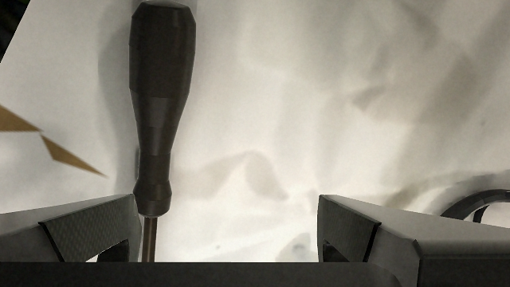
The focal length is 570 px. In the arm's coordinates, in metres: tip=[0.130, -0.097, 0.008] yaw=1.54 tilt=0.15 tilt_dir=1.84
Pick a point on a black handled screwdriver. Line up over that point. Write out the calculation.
Black handled screwdriver: at (166, 21)
Going straight down, the gripper lands at: (206, 118)
Gap right in the picture ≈ -0.014 m
Gap up in the picture ≈ 0.043 m
Picture right, in the arm's axes = (cos(yaw), sin(yaw)) = (cos(1.54), sin(1.54)) = (0.031, 1.000)
Picture up, in the arm's axes = (-sin(yaw), cos(yaw)) = (-1.000, 0.031)
Move = gap right × picture right + gap up × picture up = -0.014 × (0.031, 1.000) + 0.043 × (-1.000, 0.031) = (-0.043, -0.013) m
New position = tip + move = (0.130, -0.097) + (-0.043, -0.013) = (0.087, -0.110) m
Length of the move = √((-0.043)² + (-0.013)²) = 0.045 m
Already lined up (within 0.02 m)? 0.045 ≥ 0.02, so no
